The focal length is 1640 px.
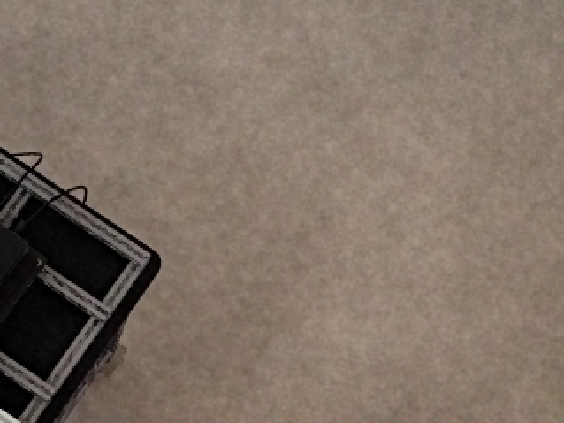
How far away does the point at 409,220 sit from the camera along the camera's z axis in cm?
300.4

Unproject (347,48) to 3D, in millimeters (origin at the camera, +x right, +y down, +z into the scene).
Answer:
(121, -303, 3089)

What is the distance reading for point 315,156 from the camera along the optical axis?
3.010 meters

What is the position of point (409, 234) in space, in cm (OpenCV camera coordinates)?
(23.1, 4.2, 299.5)

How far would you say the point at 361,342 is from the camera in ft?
9.563

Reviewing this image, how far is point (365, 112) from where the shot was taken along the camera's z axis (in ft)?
10.023

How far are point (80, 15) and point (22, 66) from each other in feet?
0.489

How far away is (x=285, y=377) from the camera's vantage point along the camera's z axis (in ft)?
9.413

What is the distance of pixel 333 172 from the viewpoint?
300.6 cm

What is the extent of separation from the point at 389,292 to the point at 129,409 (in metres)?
0.517

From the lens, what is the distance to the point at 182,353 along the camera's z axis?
2.849 metres

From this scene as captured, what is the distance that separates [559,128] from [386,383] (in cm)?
60.7

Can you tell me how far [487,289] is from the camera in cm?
298.9

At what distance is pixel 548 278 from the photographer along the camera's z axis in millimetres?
3018

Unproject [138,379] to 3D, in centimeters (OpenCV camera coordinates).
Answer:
(-24.8, 29.1, 282.0)

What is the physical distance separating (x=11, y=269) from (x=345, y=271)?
95.6 centimetres
